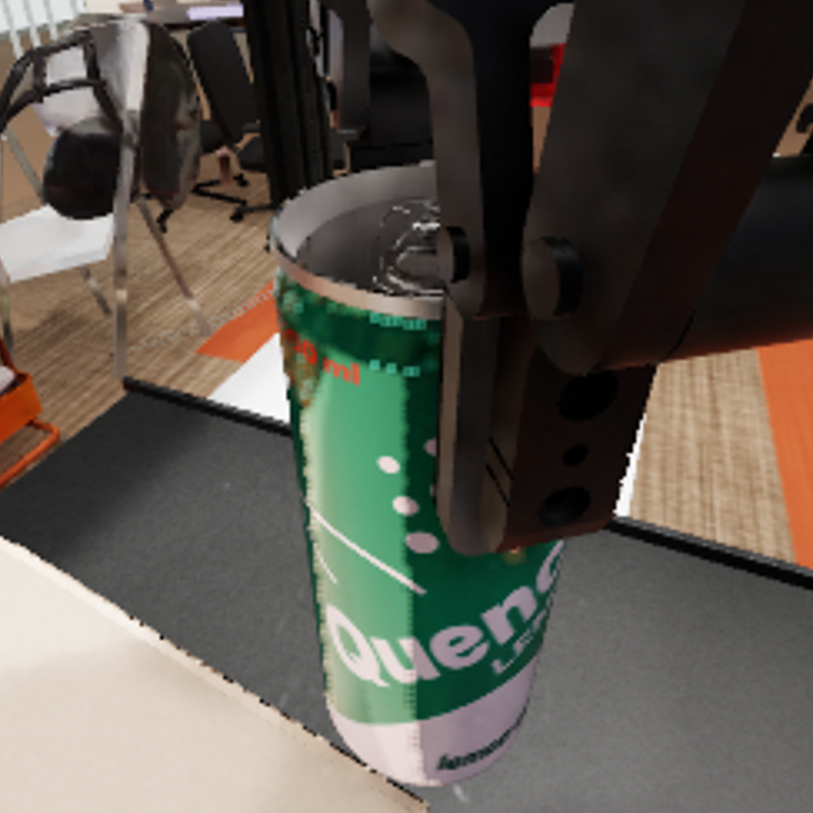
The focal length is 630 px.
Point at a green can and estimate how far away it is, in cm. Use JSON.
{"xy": [368, 314], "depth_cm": 7.5}
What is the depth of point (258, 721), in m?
0.176
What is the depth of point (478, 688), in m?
0.119
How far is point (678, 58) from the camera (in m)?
0.026
